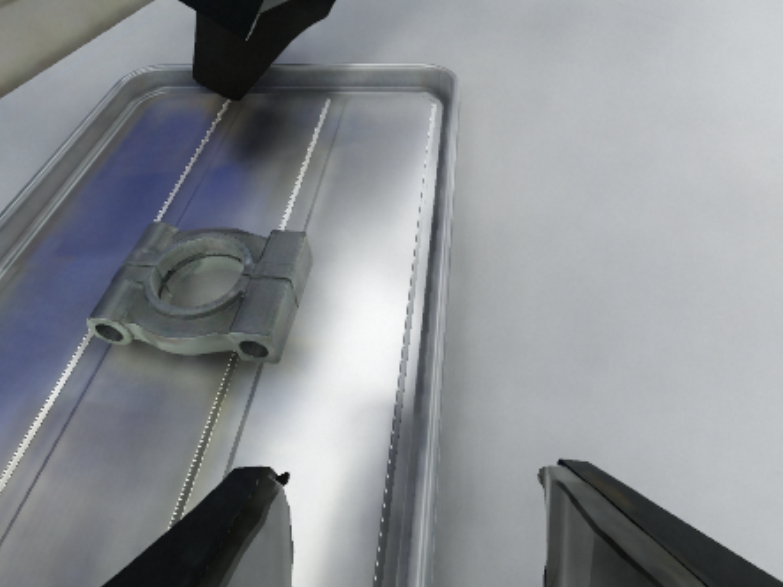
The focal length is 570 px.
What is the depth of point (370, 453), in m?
0.13
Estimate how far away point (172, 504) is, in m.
0.12
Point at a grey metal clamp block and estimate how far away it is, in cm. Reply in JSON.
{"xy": [152, 276], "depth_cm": 15.3}
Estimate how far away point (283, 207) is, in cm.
19.1
